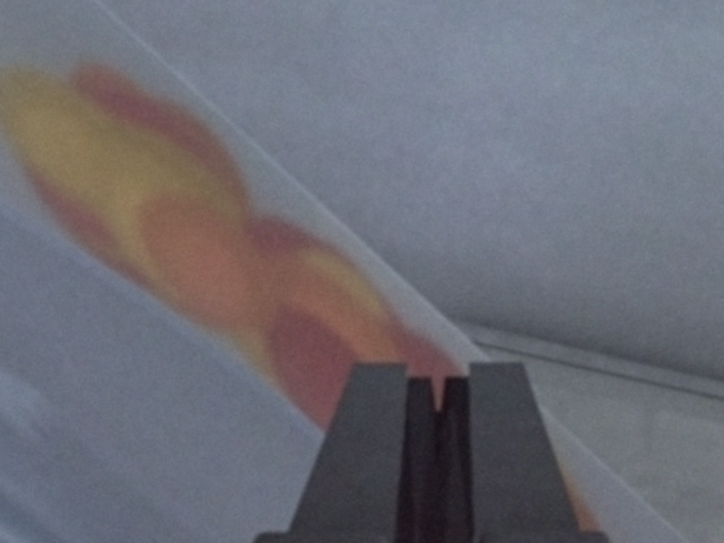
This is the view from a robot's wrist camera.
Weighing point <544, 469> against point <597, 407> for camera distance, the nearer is point <544, 469>.
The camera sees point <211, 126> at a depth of 15.9 cm.
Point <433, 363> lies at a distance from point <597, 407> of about 24.0 cm.
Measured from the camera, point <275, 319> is 15.0 cm away.
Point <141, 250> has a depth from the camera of 14.1 cm.
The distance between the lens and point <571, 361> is 40.5 cm.
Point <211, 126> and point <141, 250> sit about 2.4 cm from each other.
